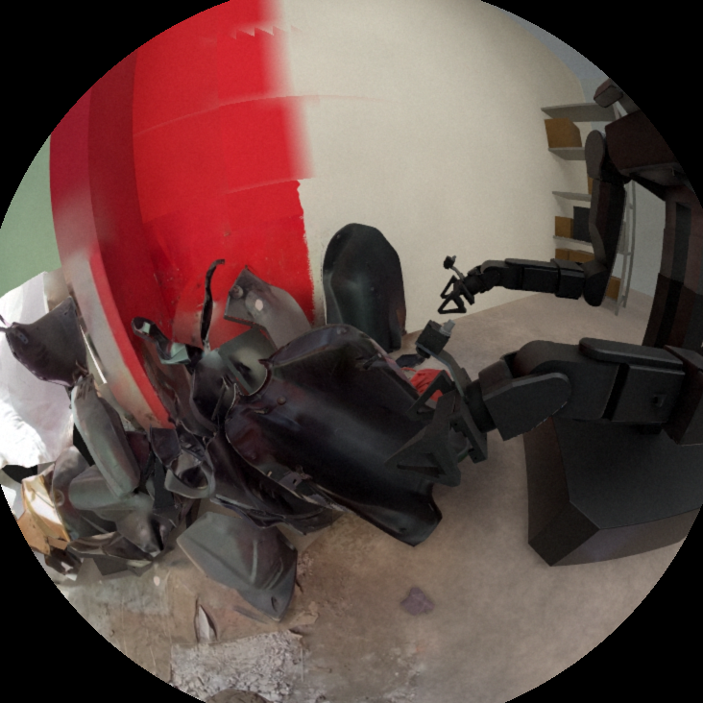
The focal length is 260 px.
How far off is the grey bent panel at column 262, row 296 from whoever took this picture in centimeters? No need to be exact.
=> about 80 centimeters
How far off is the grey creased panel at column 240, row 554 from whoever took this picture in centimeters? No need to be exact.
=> about 38 centimeters
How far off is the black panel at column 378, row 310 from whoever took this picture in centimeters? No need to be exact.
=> about 118 centimeters
